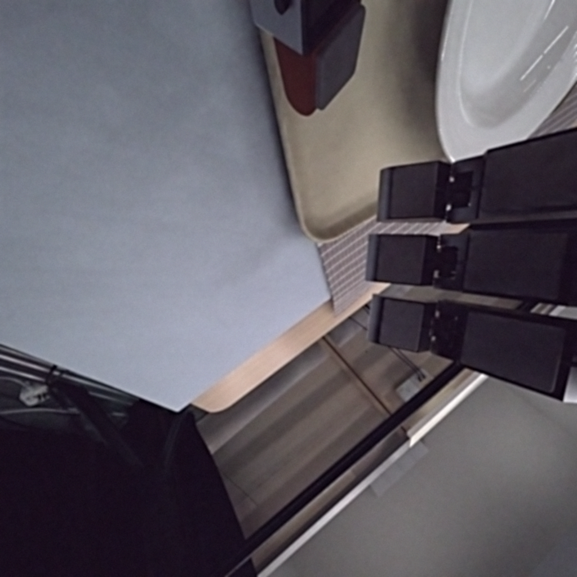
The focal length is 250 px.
camera proximity the point at (292, 511) vs the point at (59, 350) = the point at (59, 350)
lens-to-point at (120, 525) distance = 36.8 inches
the point at (562, 0) depth (from camera) = 7.8 inches
the point at (59, 350) / the point at (120, 199) distance = 4.4 inches
the point at (120, 199) or the point at (348, 4) in front = the point at (348, 4)
the point at (215, 77) distance from lens = 5.1 inches
